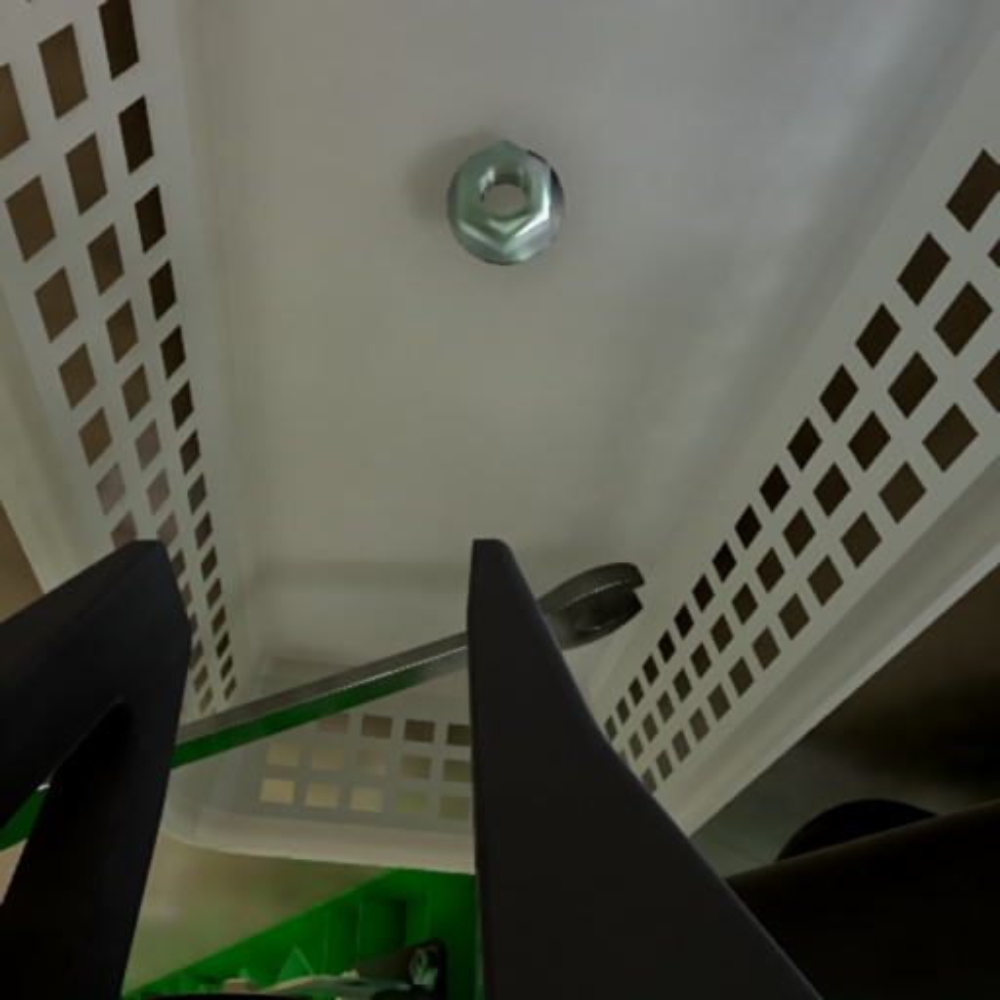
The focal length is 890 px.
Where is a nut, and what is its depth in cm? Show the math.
Pixel: (463, 200)
Edges: (478, 257), (531, 152)
Size in the image = √((531 - 478)² + (257 - 152)²) = 118 px
Physical size ≈ 1.6 cm
Distance = focal length · physical size / size in the image = 890 · 1.6 / 118 = 12.1 cm
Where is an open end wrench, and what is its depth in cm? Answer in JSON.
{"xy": [321, 704], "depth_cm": 18.7}
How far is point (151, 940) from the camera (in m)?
0.602
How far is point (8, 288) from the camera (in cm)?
9.8
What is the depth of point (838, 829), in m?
0.285
